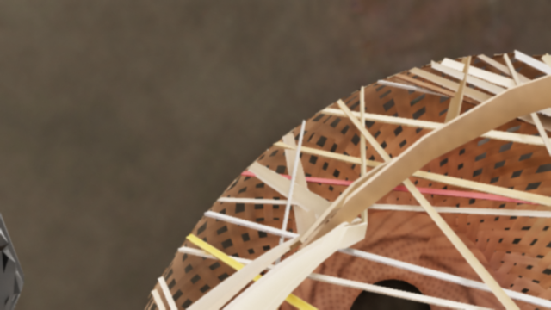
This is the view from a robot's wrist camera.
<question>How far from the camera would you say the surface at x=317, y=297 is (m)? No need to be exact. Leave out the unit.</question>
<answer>0.27</answer>
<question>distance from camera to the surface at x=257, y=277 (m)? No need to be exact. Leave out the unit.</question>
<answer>0.15</answer>
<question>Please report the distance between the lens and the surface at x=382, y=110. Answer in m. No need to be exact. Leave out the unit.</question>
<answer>0.23</answer>
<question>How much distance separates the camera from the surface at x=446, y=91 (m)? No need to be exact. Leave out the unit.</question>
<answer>0.18</answer>
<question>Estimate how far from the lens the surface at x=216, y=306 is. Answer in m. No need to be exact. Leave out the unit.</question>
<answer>0.07</answer>
